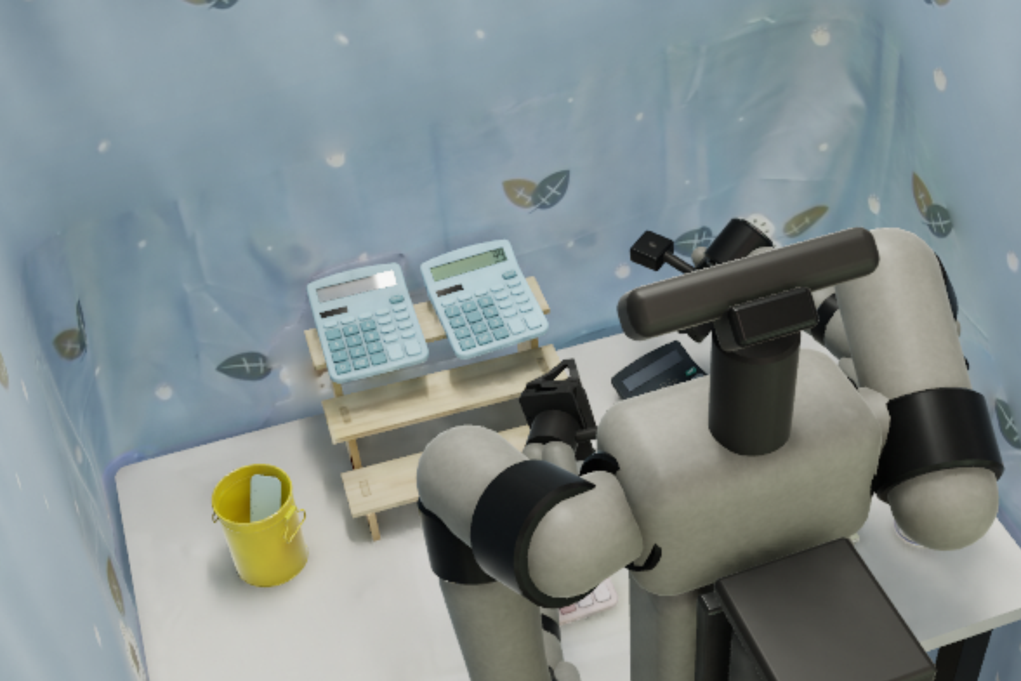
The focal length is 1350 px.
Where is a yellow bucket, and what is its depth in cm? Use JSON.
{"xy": [273, 560], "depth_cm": 158.7}
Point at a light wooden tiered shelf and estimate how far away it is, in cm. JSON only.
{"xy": [374, 417], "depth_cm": 165.1}
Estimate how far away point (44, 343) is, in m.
1.543
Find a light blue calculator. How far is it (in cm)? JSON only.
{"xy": [360, 337], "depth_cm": 164.1}
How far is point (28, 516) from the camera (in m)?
1.164
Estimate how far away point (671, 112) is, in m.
1.724
